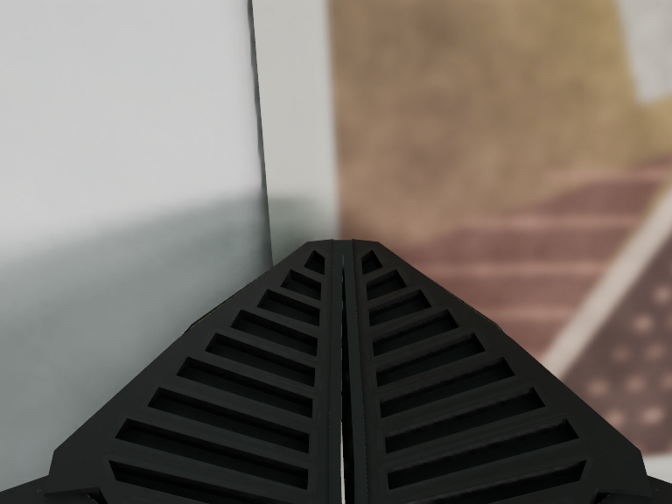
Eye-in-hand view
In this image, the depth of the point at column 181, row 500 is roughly 0.081 m.
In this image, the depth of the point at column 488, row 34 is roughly 0.134 m.
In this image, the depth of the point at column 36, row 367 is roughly 0.137 m.
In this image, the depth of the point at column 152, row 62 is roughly 0.130 m.
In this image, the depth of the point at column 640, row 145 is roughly 0.141 m.
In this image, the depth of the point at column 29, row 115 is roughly 0.129 m.
